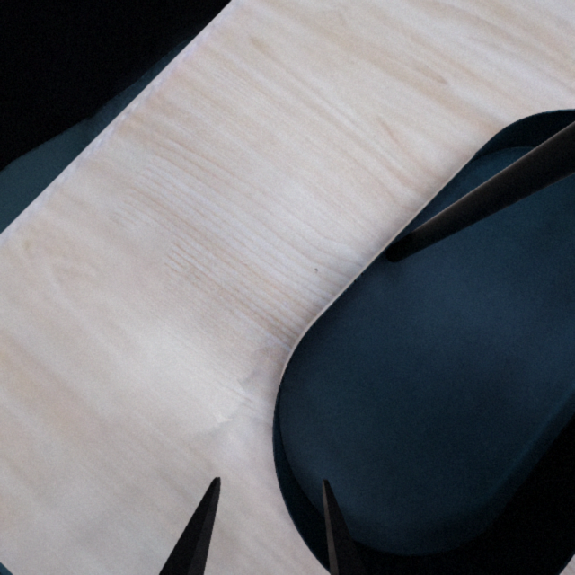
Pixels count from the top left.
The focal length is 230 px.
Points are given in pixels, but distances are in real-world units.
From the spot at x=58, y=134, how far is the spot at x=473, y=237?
131.6 cm

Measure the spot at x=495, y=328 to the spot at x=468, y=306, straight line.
2.1 cm

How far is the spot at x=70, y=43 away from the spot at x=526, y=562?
134.5 cm

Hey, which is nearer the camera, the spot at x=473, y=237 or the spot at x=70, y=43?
The spot at x=473, y=237

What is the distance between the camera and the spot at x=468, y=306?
14.9 cm

